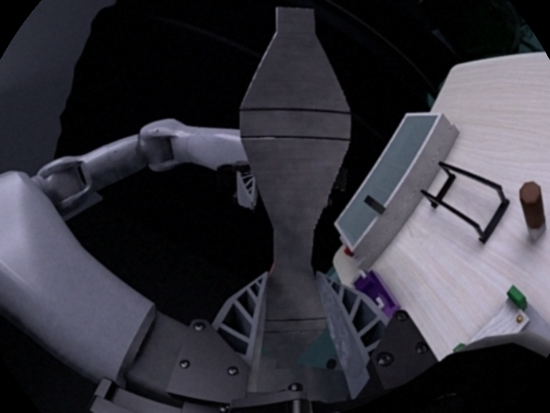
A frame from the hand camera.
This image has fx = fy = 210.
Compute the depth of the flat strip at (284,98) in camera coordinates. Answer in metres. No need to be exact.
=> 0.10
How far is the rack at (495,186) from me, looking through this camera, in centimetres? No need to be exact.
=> 15
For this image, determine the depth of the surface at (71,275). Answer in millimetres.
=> 179
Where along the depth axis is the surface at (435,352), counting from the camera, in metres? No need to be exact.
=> 0.16
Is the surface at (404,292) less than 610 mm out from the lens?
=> Yes.
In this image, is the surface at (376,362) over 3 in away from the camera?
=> No.
